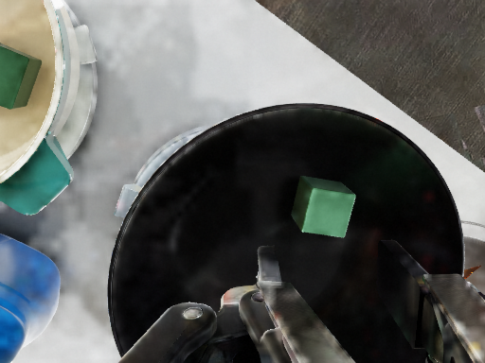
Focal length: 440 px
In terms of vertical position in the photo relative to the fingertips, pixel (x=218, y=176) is further up.
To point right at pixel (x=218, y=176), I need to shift 4.5 cm to the left and 1.6 cm up.
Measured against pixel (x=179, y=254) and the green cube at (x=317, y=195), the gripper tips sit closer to the green cube at (x=317, y=195).
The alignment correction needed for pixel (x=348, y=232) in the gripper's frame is 3.3 cm to the right and 2.3 cm down.
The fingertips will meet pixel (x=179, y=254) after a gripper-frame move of 6.7 cm to the left, 2.9 cm down and 7.9 cm forward.
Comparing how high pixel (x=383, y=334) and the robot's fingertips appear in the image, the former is lower.
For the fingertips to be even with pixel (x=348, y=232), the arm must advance 9.7 cm.
